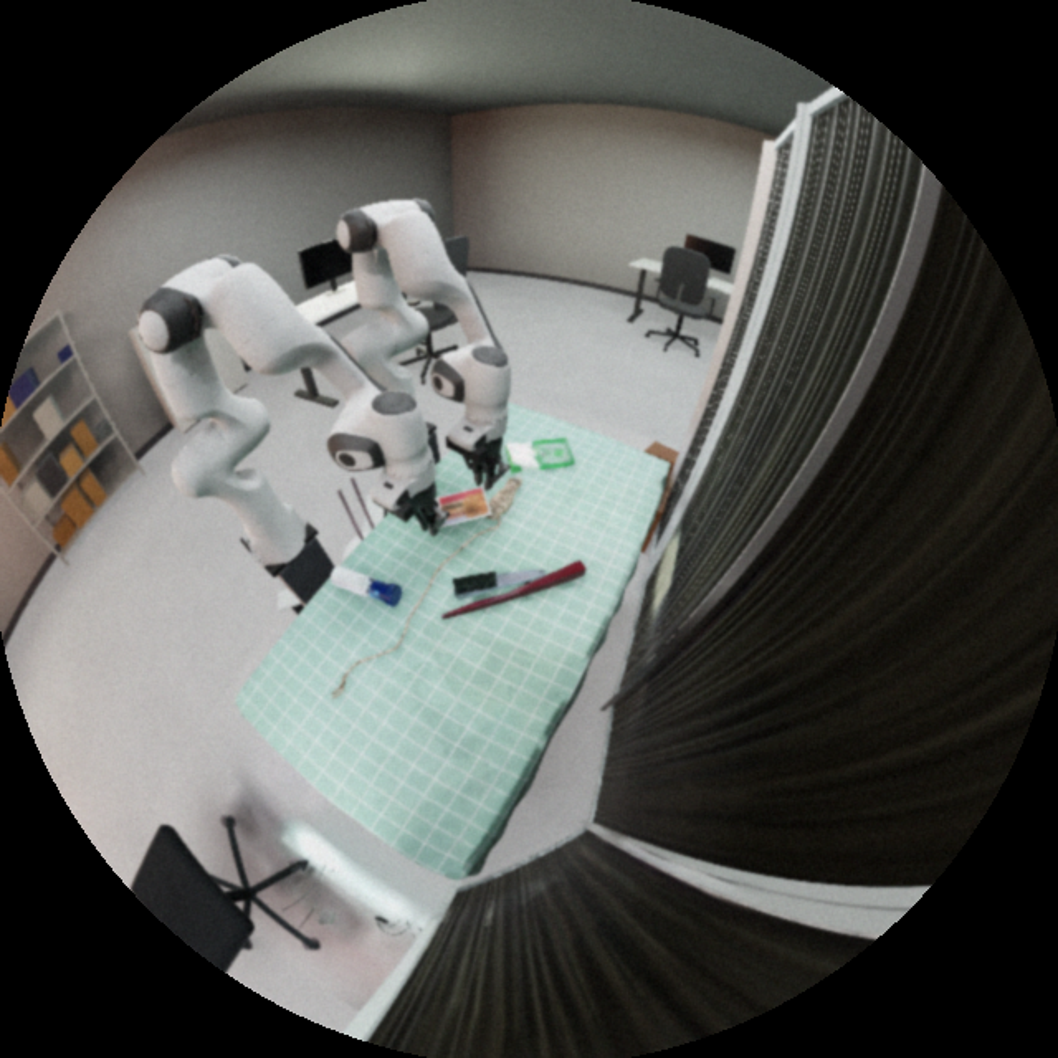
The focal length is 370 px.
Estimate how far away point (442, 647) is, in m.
0.697
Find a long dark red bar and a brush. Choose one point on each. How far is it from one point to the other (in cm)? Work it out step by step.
Long dark red bar: pixel (543, 582), depth: about 77.0 cm
Brush: pixel (465, 590), depth: about 75.9 cm
Gap across the image: about 16.3 cm
Depth gap = 77.0 - 75.9 = 1.1 cm
Distance = sqrt(gap across the image^2 + depth gap^2) = sqrt(16.3^2 + 1.1^2) = 16.3 cm
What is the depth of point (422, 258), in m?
0.533
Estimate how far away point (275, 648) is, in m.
0.656
